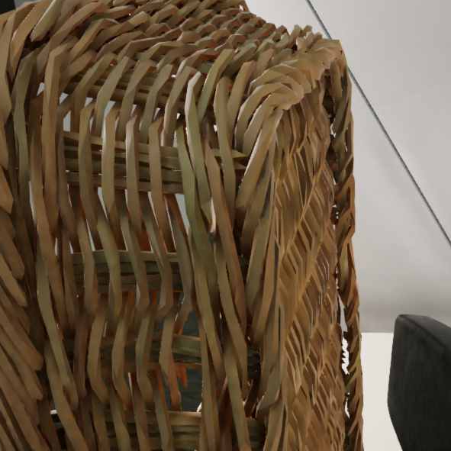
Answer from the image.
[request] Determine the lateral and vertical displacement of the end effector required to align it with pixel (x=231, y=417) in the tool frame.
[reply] right by 2.2 centimetres, down by 3.1 centimetres
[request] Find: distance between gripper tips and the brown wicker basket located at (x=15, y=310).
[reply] 3.1 centimetres
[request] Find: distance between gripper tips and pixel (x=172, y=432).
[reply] 4.6 centimetres
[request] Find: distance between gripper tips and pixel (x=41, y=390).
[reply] 3.4 centimetres
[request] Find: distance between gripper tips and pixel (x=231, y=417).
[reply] 4.3 centimetres
